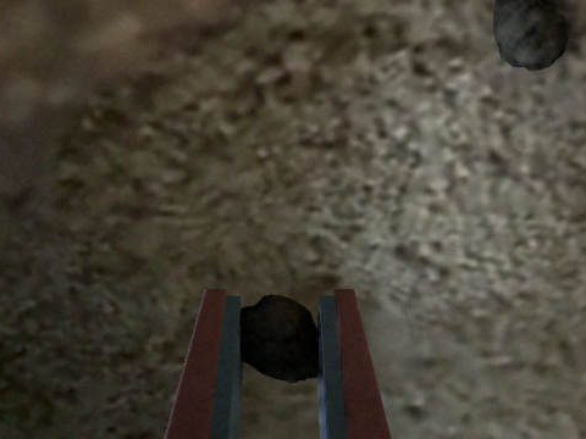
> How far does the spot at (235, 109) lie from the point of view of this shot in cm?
About 21 cm
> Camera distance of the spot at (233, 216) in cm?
About 22 cm
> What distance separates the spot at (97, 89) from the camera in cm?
About 21 cm
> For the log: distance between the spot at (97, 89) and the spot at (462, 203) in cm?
About 11 cm
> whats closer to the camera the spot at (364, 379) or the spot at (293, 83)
The spot at (364, 379)
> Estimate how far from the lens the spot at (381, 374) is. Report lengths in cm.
About 23 cm
